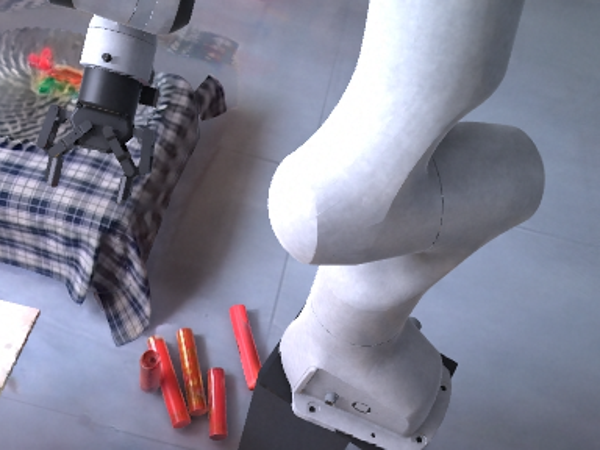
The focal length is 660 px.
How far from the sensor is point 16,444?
120.4cm

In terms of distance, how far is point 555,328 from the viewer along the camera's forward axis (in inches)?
62.52

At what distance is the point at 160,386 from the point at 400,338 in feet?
2.376

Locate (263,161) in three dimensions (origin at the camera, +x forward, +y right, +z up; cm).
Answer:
(176.4, -9.9, 17.0)

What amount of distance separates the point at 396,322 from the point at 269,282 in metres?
0.863

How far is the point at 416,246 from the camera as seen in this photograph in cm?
56.0

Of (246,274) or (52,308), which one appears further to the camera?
(246,274)

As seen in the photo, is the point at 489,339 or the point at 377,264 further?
the point at 489,339

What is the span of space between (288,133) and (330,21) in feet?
1.931

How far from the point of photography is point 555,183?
6.265 feet

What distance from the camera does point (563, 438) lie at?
55.61 inches

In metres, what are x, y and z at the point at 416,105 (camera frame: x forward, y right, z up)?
(0.482, 0.085, 0.087)

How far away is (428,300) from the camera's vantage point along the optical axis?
61.97 inches

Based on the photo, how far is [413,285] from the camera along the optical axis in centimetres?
63.5

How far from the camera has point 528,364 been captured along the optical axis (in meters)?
1.512

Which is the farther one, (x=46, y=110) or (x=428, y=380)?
(x=46, y=110)

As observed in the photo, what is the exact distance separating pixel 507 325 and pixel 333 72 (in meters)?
0.943
